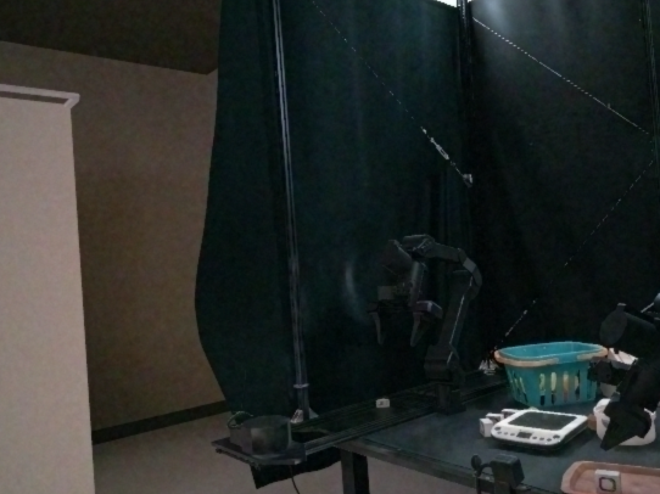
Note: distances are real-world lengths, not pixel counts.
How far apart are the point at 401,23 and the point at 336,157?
53.9cm

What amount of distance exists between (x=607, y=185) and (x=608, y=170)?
0.041 meters

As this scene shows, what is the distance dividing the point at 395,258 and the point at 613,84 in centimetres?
82.9

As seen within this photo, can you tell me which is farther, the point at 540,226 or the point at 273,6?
the point at 540,226

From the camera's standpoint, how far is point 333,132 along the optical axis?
1.604m

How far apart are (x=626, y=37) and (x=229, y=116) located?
107.8cm

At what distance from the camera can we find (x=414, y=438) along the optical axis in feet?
4.222

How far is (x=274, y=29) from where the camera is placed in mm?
1477

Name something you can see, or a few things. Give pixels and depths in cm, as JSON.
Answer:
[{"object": "white induction cooker", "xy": [516, 428], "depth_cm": 118.7}, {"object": "white block", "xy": [613, 480], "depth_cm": 90.1}, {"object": "basket", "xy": [532, 361], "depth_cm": 140.6}]

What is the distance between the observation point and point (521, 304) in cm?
182.6

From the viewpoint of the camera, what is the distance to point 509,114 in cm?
183.4

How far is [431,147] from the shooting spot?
6.030ft

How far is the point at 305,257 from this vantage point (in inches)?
59.43

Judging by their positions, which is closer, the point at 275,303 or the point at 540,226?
the point at 275,303

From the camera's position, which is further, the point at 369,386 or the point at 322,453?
the point at 369,386

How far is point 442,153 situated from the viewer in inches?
73.41

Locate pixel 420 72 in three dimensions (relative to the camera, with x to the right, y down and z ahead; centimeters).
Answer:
(28.9, -55.6, 184.3)

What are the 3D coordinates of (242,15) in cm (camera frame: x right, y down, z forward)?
(-21.8, -58.3, 147.3)
